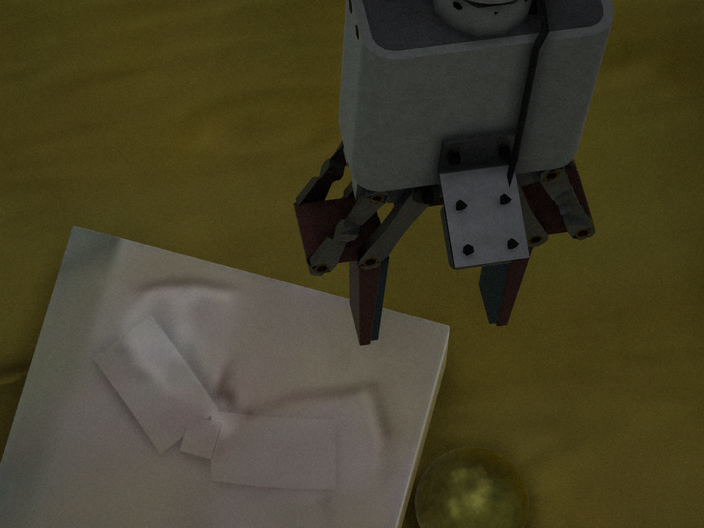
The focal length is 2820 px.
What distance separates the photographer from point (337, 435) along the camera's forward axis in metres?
1.16

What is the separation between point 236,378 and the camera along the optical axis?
1.16 metres

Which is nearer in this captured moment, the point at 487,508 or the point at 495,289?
the point at 495,289

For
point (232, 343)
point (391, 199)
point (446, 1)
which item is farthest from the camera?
point (232, 343)

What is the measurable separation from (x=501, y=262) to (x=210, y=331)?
0.654ft

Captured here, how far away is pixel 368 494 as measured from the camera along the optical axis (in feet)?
3.78

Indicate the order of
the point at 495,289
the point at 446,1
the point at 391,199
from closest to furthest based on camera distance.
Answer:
1. the point at 446,1
2. the point at 391,199
3. the point at 495,289

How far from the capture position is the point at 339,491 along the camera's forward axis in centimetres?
115.1

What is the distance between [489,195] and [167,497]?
0.23 m

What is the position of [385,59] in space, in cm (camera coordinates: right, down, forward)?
(1.1, -6.8, 93.4)

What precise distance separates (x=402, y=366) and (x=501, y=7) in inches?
10.46

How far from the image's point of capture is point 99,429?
1158mm

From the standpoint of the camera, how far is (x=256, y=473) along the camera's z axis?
115.2 centimetres

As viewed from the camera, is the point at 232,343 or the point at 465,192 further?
the point at 232,343

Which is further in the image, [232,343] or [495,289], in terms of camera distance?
[232,343]

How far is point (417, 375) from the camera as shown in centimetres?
116.2

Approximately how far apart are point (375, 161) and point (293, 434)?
202mm

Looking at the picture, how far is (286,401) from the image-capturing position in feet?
3.81

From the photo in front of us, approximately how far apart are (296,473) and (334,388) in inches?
1.53

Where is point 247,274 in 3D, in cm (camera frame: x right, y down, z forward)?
(-4.3, 0.4, 117.2)

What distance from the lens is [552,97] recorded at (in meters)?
0.97

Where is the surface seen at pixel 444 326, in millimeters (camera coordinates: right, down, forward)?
(38, 26, 1166)

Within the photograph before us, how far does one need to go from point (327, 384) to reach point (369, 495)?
0.05m
